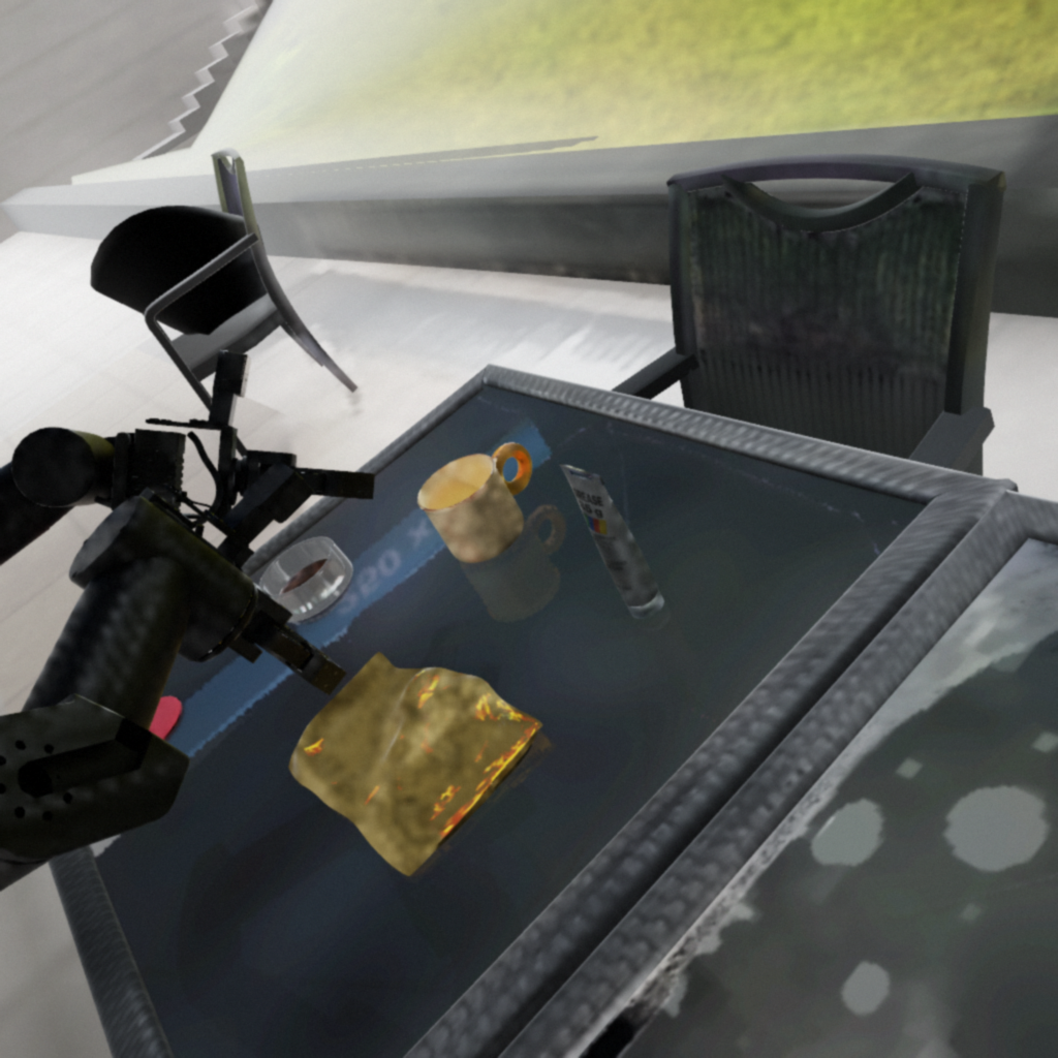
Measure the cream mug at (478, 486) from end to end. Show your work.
Physical size ~ 11.3 cm
Opposite edges: (459, 458), (516, 540)
Size in pixels = sqrt((516 - 459)**2 + (540 - 458)**2) = 100 px
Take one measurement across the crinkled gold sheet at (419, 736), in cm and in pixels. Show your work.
Physical size ~ 16.6 cm
Opposite edges: (347, 817), (475, 675)
Size in pixels = sqrt((475 - 347)**2 + (817 - 675)**2) = 191 px
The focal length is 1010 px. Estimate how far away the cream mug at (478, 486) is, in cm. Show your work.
Depth = focal length * physical size / size in pixels = 1010 * 11.3 / 100 = 114.1 cm
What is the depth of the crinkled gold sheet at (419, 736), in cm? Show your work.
Depth = focal length * physical size / size in pixels = 1010 * 16.6 / 191 = 87.8 cm
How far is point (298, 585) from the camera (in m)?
1.198
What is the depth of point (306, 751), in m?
0.962
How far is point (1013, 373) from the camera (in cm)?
208.4
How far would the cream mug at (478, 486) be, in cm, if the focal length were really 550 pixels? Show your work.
Depth = focal length * physical size / size in pixels = 550 * 11.3 / 100 = 62.1 cm
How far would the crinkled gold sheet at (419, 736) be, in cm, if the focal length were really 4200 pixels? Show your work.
Depth = focal length * physical size / size in pixels = 4200 * 16.6 / 191 = 365.0 cm
